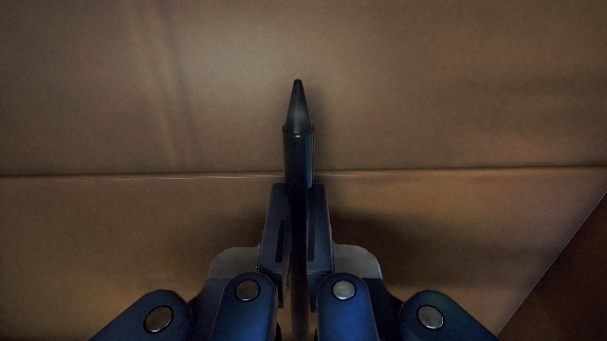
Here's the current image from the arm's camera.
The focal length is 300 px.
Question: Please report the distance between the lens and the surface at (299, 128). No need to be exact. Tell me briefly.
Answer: The camera sees the surface at (299, 128) at a depth of 0.09 m.

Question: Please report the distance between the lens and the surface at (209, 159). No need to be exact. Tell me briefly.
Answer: The camera sees the surface at (209, 159) at a depth of 0.12 m.

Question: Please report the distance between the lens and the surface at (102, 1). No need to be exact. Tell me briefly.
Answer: The camera sees the surface at (102, 1) at a depth of 0.09 m.

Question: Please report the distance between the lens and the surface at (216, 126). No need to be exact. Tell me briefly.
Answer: The camera sees the surface at (216, 126) at a depth of 0.11 m.

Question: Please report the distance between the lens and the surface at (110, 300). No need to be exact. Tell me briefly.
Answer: The camera sees the surface at (110, 300) at a depth of 0.16 m.

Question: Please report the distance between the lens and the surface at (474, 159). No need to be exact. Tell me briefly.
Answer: The camera sees the surface at (474, 159) at a depth of 0.12 m.

